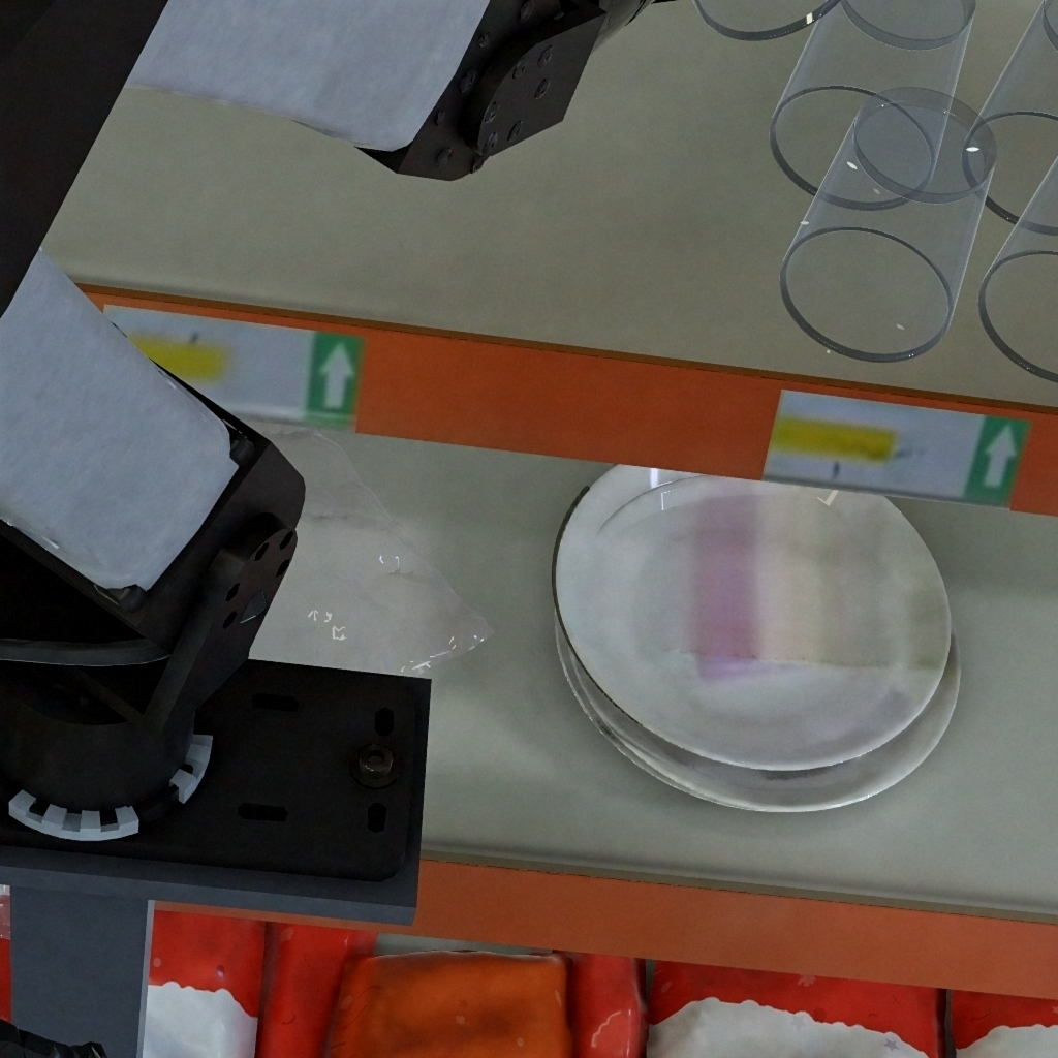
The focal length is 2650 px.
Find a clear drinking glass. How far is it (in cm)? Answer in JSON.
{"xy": [878, 279], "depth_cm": 95.7}
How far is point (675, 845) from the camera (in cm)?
129.4
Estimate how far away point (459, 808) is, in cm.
128.8
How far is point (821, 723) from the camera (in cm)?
131.3
